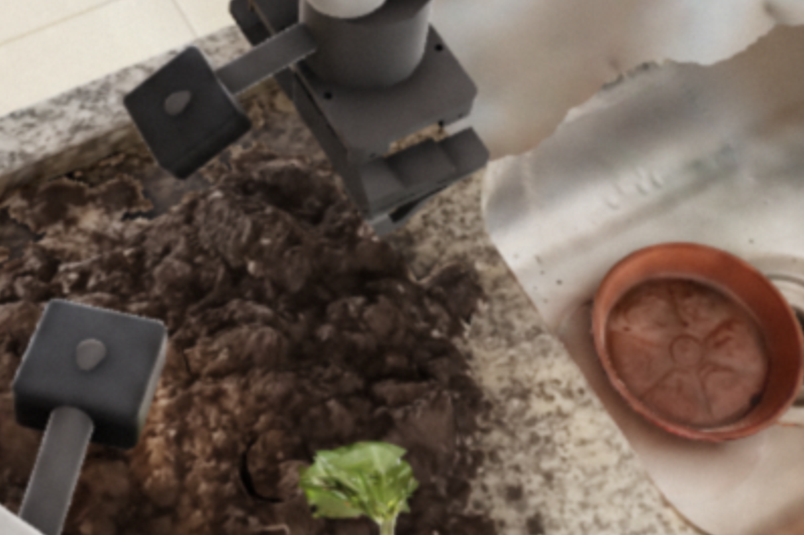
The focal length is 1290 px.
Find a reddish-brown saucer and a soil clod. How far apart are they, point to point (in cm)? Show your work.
Reddish-brown saucer: pixel (701, 376), depth ≈ 86.2 cm
Soil clod: pixel (378, 380), depth ≈ 64.4 cm
Difference across the image ≈ 23.4 cm
Depth difference = 86.2 - 64.4 = 21.8 cm
Distance = sqrt(difference across the image^2 + depth difference^2) = sqrt(23.4^2 + 21.8^2) = 32.0 cm
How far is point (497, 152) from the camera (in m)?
0.66
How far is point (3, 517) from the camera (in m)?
0.34
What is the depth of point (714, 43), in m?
0.68
